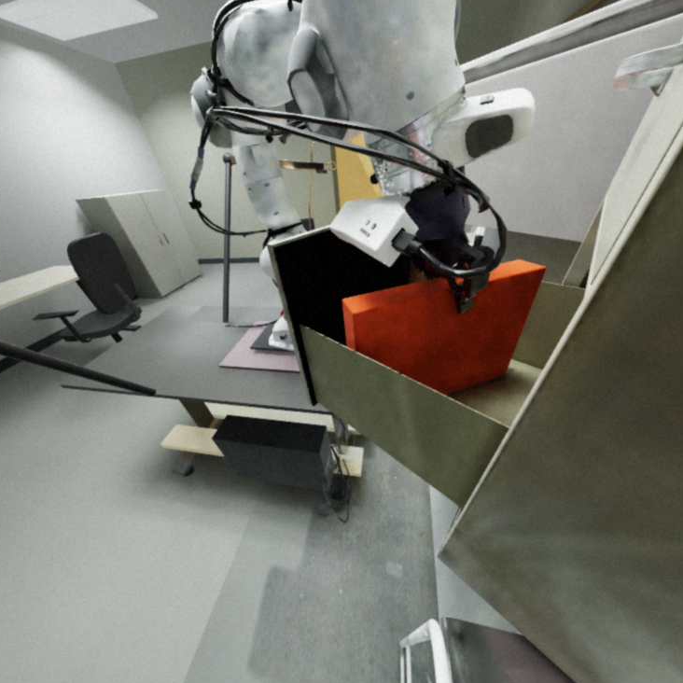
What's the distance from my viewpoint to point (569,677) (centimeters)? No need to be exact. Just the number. 28
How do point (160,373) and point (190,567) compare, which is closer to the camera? point (160,373)
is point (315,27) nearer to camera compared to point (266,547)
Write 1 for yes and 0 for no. 1
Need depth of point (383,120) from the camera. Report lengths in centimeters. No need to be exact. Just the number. 18
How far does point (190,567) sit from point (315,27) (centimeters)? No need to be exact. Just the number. 166
